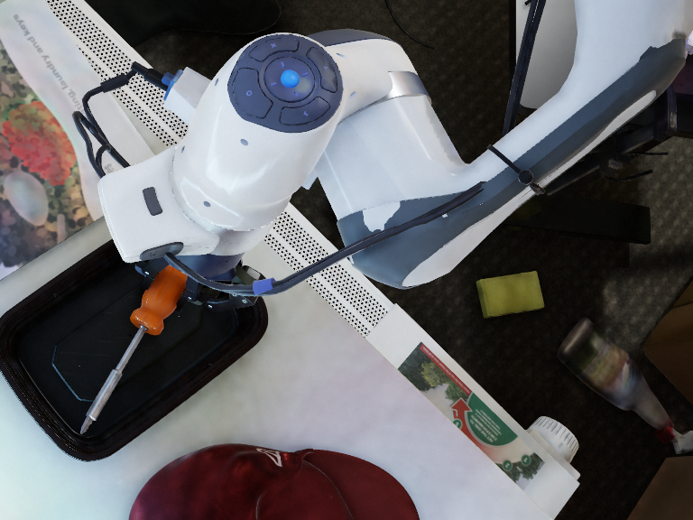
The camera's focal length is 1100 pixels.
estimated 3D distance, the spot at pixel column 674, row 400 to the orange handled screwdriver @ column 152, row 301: 4.4 feet
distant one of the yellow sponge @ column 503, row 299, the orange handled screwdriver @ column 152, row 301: the yellow sponge
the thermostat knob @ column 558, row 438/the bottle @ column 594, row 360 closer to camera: the thermostat knob
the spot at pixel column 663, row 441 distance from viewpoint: 6.5 feet
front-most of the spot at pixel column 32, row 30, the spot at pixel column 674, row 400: the spot at pixel column 32, row 30
